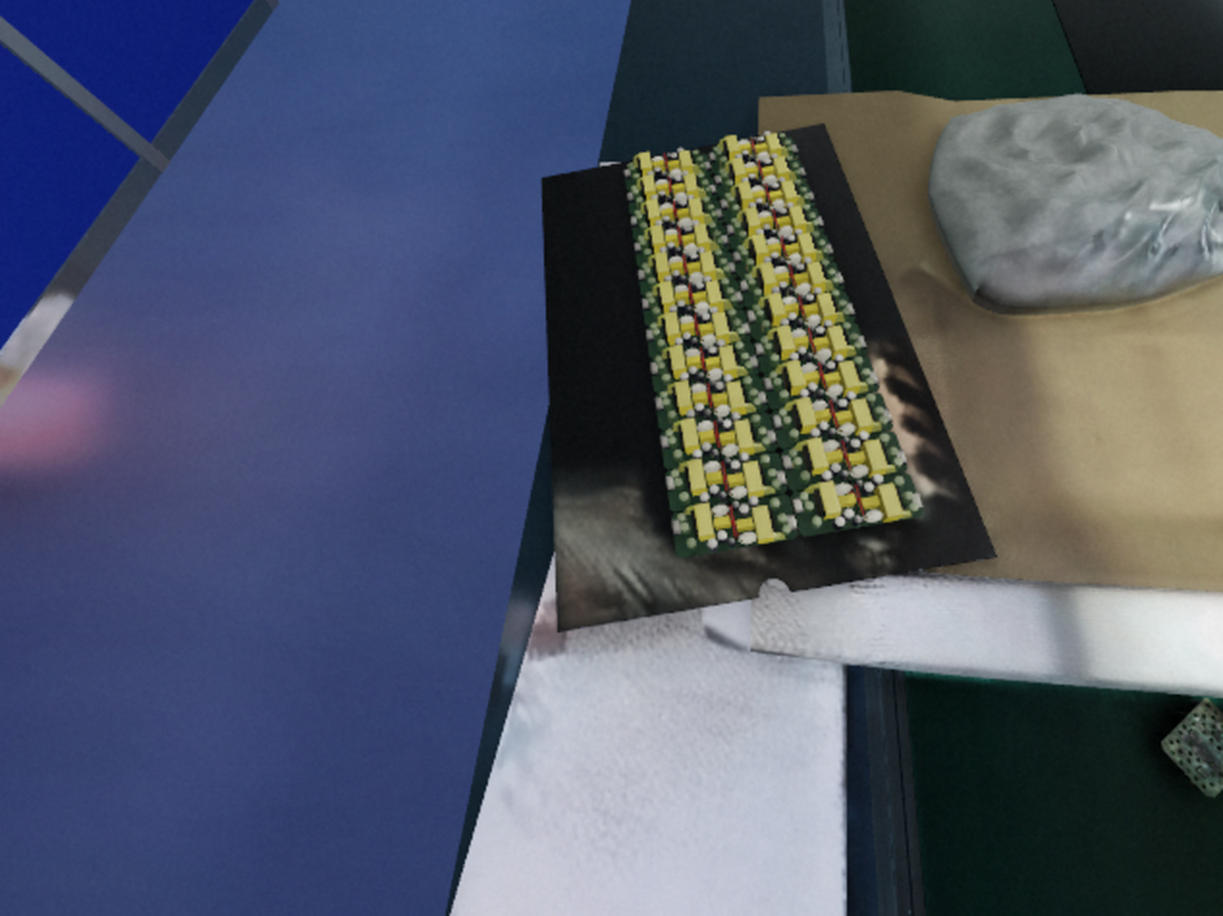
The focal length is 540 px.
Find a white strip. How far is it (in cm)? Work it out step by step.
Pixel: (820, 625)
Endpoints: (1076, 686), (1085, 584)
Apparent size = √((1085 − 1076)² + (686 − 584)²) = 102 px
True size ≈ 6.9 cm
Distance from the camera = focal length × true size ÷ apparent size = 540 × 6.9 ÷ 102 = 36.5 cm
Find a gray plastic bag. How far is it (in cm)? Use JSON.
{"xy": [1067, 193], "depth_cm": 48.0}
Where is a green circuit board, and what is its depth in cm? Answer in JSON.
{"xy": [1206, 731], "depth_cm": 35.3}
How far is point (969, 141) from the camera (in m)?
0.563
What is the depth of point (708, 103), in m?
0.708
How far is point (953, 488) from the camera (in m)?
0.429
